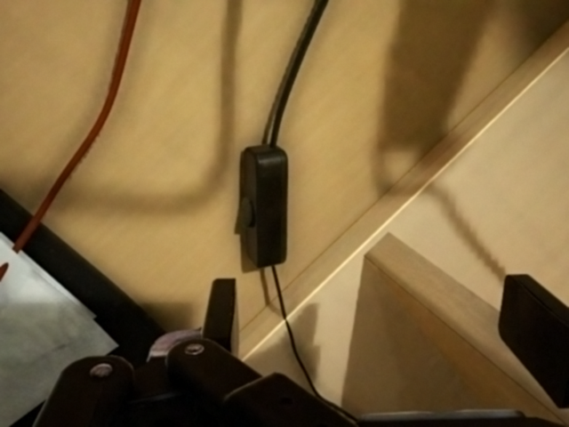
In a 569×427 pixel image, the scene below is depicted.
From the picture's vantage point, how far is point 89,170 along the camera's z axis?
0.215 metres

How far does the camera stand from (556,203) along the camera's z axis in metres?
0.337

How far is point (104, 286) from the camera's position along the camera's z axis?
236 millimetres

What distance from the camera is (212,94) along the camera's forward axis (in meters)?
0.225

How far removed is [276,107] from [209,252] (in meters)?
0.078

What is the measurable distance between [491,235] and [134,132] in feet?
0.728

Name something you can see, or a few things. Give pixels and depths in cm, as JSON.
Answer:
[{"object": "thin red cable", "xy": [97, 127], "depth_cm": 19.9}, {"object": "black desk lamp cord", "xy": [301, 52], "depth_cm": 22.5}, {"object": "black cord switch", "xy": [272, 243], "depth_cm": 24.6}]

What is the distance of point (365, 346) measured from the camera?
0.311 metres

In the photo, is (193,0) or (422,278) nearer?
(193,0)

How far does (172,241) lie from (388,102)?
12.9 centimetres

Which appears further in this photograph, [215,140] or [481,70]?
[481,70]

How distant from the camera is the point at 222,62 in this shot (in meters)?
0.221

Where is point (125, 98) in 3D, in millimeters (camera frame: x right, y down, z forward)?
(-64, -47, 210)

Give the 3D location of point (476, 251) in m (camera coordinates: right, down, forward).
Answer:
(0.119, 0.023, 0.321)

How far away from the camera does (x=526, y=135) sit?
298 millimetres

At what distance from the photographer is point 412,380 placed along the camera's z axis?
0.347 meters

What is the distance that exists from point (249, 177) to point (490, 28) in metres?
0.155
